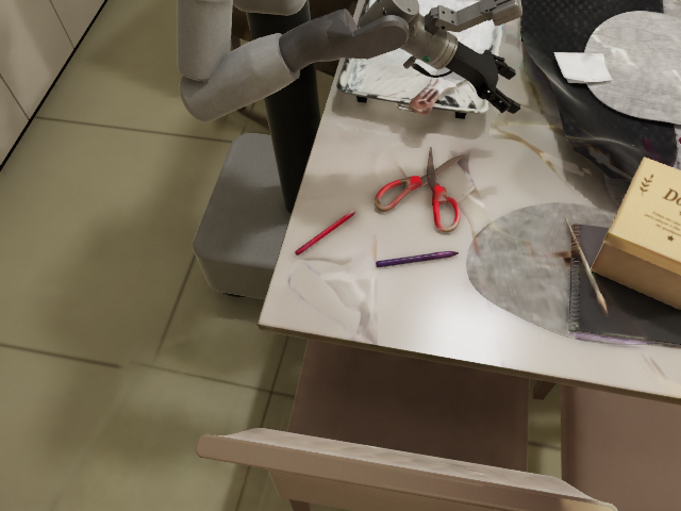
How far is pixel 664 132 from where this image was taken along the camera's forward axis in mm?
1207

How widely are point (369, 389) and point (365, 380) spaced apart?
2.0 centimetres

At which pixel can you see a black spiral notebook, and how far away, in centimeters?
(631, 313), 100.2 centimeters

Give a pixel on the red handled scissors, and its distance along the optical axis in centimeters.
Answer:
[437,191], 114.7 centimeters

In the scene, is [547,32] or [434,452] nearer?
[434,452]

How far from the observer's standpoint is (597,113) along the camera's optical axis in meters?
1.238

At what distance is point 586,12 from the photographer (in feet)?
4.599

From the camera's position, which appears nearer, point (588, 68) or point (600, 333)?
point (600, 333)

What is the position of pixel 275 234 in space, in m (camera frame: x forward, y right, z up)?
(1.783, -0.183, 0.058)

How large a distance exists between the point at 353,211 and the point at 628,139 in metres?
0.537

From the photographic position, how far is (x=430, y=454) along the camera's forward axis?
1226 millimetres

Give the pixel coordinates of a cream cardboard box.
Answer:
[645, 274]

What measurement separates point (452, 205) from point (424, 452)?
1.571 feet

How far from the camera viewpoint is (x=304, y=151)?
157.9 centimetres

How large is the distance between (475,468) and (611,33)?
0.981 metres

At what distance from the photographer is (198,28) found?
3.148 feet

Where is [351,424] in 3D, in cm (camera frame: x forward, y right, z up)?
(126.4, 2.2, -33.4)

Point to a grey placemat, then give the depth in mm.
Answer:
[500,266], 1069 mm

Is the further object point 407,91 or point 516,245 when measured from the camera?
point 407,91

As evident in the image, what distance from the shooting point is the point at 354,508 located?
4.021 feet

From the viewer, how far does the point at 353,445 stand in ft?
3.104
